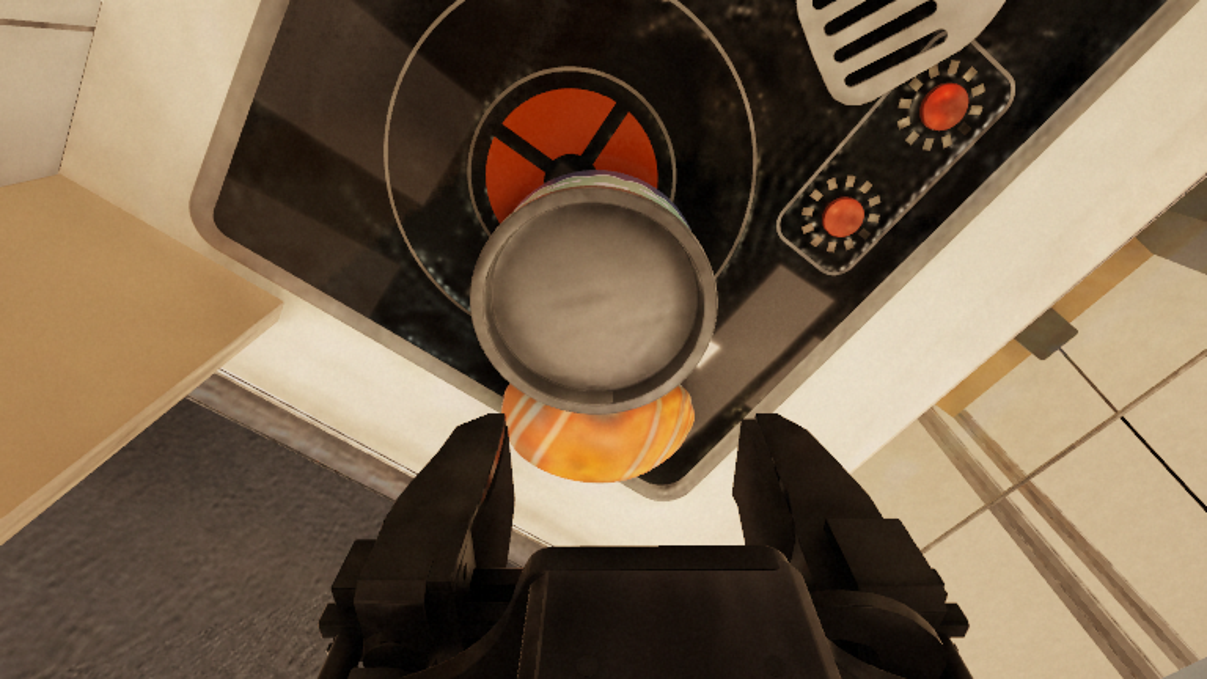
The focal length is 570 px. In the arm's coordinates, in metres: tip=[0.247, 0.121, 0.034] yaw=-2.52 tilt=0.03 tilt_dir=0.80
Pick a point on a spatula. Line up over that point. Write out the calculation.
Spatula: pixel (950, 16)
Going straight down, the gripper lands at: (626, 365)
Gap right in the picture ≈ 0.075 m
Gap up in the picture ≈ 0.089 m
Picture right, in the arm's axes = (cos(yaw), sin(yaw)) = (cos(-2.52), sin(-2.52)) = (-0.813, -0.582)
Picture up, in the arm's axes = (-sin(yaw), cos(yaw)) = (0.582, -0.813)
Move = gap right * picture right + gap up * picture up = 0.075 * (-0.813, -0.582) + 0.089 * (0.582, -0.813) = (-0.009, -0.116) m
Target = tip + move = (0.247, 0.121) + (-0.009, -0.116) = (0.238, 0.005) m
Distance to move = sqrt((-0.009)^2 + (-0.116)^2) = 0.116 m
Lined up before moving (within 0.02 m)? 0.116 >= 0.02, so no
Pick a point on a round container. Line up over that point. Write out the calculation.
Round container: pixel (615, 288)
Going straight down, the gripper lands at: (626, 365)
Gap right in the picture ≈ -0.003 m
Gap up in the picture ≈ 0.025 m
Picture right, in the arm's axes = (cos(yaw), sin(yaw)) = (cos(-2.52), sin(-2.52)) = (-0.813, -0.582)
Picture up, in the arm's axes = (-sin(yaw), cos(yaw)) = (0.582, -0.813)
Move = gap right * picture right + gap up * picture up = -0.003 * (-0.813, -0.582) + 0.025 * (0.582, -0.813) = (0.017, -0.019) m
Target = tip + move = (0.247, 0.121) + (0.017, -0.019) = (0.264, 0.102) m
Distance to move = sqrt(0.017^2 + (-0.019)^2) = 0.025 m
Lined up before moving (within 0.02 m)? 0.025 >= 0.02, so no
